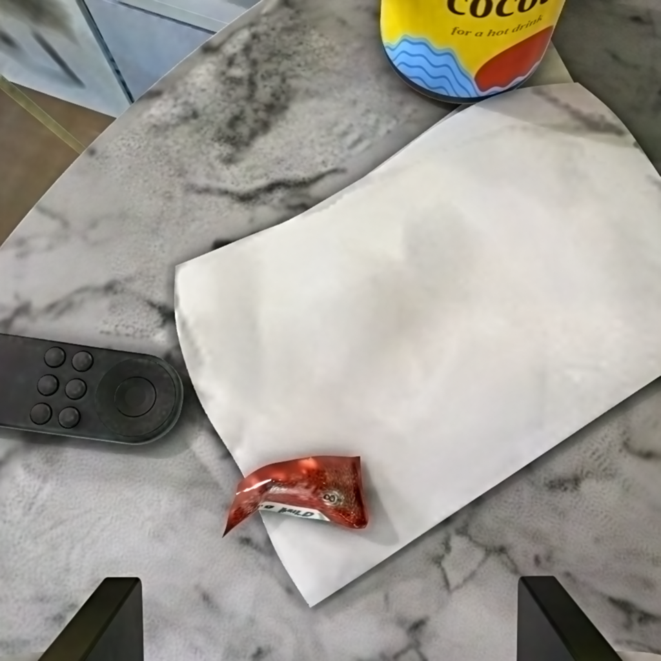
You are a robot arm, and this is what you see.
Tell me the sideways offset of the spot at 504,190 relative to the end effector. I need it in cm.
7.9 centimeters right
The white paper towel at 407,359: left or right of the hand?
right
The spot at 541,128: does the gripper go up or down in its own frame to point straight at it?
up
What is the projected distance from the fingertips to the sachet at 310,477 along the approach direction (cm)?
approx. 11.3 centimeters
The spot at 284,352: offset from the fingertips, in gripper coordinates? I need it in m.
0.020 meters left, then 0.041 meters up, then 0.153 meters forward
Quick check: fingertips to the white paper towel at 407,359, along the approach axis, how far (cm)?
approx. 15.2 centimeters
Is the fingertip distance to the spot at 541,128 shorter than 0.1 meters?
no
